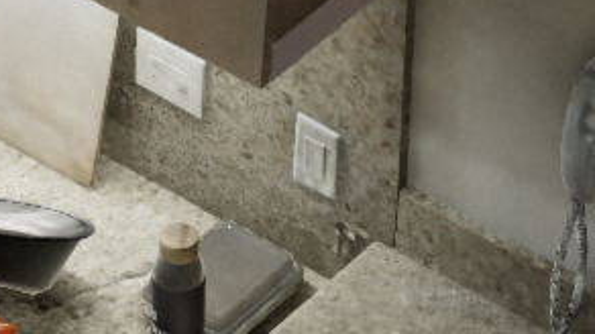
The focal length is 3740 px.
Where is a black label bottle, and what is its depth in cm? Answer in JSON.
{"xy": [178, 306], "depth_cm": 484.5}
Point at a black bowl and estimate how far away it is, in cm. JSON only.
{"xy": [21, 229], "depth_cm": 492.7}
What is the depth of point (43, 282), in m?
4.994
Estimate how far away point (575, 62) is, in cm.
458.4
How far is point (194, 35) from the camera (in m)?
4.519
